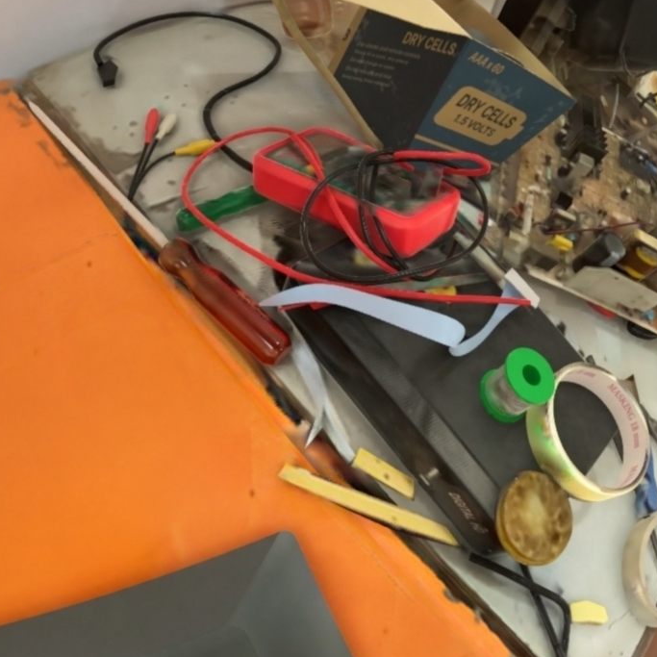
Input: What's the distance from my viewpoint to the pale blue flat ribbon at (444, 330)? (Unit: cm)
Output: 22.8 cm
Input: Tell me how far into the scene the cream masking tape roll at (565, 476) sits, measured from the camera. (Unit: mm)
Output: 258 mm
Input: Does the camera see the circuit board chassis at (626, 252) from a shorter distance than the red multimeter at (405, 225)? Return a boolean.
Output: false
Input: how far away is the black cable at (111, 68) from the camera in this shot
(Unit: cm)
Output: 40.5 cm
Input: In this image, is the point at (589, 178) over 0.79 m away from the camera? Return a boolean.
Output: false
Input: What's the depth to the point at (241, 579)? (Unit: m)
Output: 0.211 m
